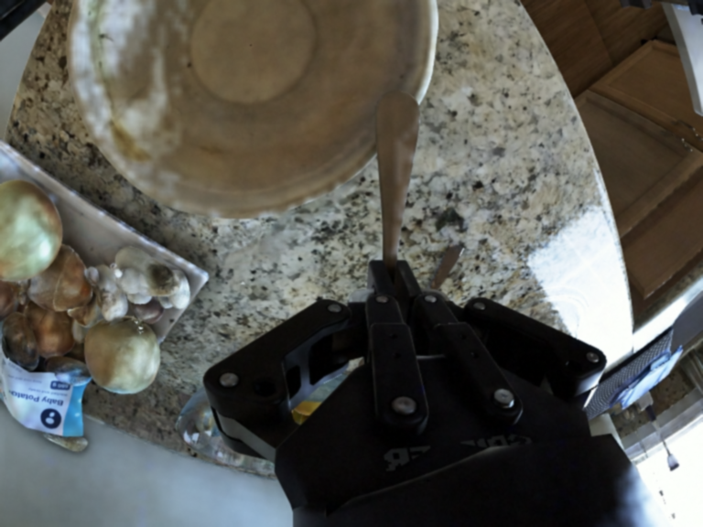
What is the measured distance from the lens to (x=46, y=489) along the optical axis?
0.765ft

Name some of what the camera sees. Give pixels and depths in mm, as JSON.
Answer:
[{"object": "silver fork", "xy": [395, 177], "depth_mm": 148}, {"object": "garlic bulb", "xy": [141, 268], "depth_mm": 261}, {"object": "yellow onion", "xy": [108, 350], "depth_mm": 273}]

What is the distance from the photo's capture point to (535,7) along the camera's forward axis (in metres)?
0.842

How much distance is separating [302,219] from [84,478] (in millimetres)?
443

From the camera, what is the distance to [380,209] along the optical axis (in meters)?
0.297

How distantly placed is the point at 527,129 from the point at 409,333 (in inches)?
9.65

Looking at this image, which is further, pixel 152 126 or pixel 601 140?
pixel 601 140

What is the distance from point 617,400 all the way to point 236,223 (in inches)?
39.92

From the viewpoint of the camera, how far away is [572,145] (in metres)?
0.263

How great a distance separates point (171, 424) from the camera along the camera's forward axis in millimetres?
428

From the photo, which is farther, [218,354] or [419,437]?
[218,354]

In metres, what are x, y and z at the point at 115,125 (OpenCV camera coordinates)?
(-0.140, -0.082, 0.158)

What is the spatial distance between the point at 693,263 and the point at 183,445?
40.52 inches

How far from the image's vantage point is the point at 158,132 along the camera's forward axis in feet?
0.603

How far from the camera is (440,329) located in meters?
0.104

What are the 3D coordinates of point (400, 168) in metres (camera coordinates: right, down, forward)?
(0.022, -0.042, 0.147)

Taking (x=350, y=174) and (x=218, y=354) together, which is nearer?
(x=350, y=174)

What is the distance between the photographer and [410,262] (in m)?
0.339
